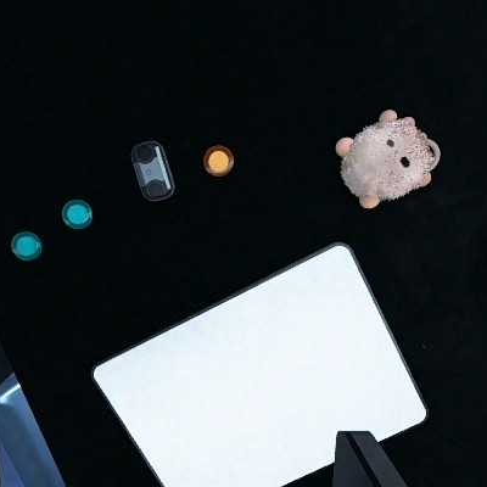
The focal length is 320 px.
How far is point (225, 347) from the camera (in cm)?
33.2
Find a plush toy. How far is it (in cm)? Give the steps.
Location: (370, 158)
Opposite edges: (367, 126), (409, 192)
Size in the image = sqrt((409 - 367)**2 + (192 - 126)**2) = 78 px
Real size ~ 6.9 cm
Depth = focal length * real size / size in the image = 320 * 6.9 / 78 = 28.3 cm
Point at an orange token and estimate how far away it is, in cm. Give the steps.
Location: (217, 155)
Opposite edges: (203, 161), (233, 161)
Size in the image = 233 - 203 = 30 px
Real size ~ 2.8 cm
Depth = focal length * real size / size in the image = 320 * 2.8 / 30 = 29.9 cm
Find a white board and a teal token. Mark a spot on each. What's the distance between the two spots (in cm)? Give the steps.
White board: at (216, 374), depth ~ 33.7 cm
Teal token: at (82, 212), depth ~ 30.8 cm
Gap across the image ~ 21.3 cm
Depth gap = 33.7 - 30.8 = 2.9 cm
Total distance = sqrt(gap across the image**2 + depth gap**2) = sqrt(21.3**2 + 2.9**2) = 21.5 cm
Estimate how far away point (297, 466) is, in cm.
35.7
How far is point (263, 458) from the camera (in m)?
0.35
